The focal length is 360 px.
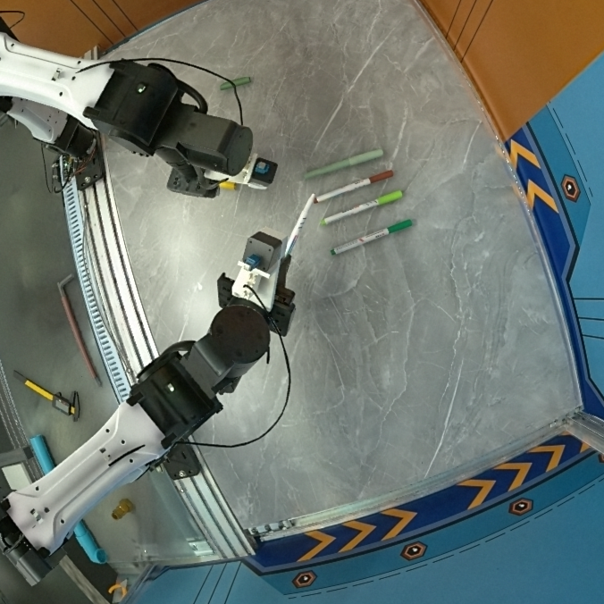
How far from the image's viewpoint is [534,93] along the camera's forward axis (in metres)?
0.41

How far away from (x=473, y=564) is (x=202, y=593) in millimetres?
498

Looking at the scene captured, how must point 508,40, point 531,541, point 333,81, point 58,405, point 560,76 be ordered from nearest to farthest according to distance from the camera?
point 560,76
point 531,541
point 508,40
point 333,81
point 58,405

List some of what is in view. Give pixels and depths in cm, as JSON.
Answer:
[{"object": "caliper", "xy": [62, 405], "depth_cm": 63.1}]

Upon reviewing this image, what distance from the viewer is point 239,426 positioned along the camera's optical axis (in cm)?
60.6

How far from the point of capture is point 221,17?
0.61 meters

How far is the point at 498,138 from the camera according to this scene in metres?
0.56

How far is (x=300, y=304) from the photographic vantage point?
0.59m

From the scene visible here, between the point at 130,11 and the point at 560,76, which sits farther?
the point at 130,11

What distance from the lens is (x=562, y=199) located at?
460 mm

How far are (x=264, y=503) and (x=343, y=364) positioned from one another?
12.46 inches

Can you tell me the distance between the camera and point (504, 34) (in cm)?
40.3

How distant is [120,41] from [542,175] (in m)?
1.01

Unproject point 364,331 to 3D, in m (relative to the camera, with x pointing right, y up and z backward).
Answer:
(0.103, -0.047, -0.577)

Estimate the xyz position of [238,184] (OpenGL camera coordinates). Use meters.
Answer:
(-0.114, 0.205, -0.599)

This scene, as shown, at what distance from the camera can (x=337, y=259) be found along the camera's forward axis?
58.0 cm

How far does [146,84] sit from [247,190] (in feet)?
1.07

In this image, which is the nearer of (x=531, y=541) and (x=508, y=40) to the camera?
(x=531, y=541)
